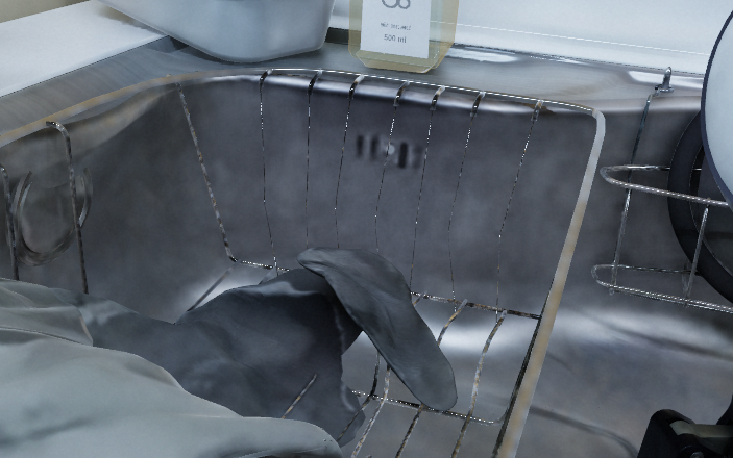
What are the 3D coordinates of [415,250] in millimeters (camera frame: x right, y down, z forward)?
(34, 15, 625)

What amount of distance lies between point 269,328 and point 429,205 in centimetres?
17.0

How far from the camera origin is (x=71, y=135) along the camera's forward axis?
48.4 centimetres

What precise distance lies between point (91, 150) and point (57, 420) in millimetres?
312

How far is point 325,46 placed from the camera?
68.3 cm

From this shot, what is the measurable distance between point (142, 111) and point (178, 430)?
0.371m

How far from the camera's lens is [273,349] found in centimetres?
47.5

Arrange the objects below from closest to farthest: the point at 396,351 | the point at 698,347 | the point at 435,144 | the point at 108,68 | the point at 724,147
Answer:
the point at 724,147 → the point at 396,351 → the point at 108,68 → the point at 435,144 → the point at 698,347

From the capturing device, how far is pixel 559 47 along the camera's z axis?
0.680 meters

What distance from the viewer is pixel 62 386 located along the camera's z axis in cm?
22.5

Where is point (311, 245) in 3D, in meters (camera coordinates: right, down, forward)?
(-0.039, 0.012, 0.645)

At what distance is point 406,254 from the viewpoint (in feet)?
2.062

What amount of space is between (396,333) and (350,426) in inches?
2.04

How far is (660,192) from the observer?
1.826 ft

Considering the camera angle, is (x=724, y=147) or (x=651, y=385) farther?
(x=651, y=385)

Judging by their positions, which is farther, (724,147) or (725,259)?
(725,259)

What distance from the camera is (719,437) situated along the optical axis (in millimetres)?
377

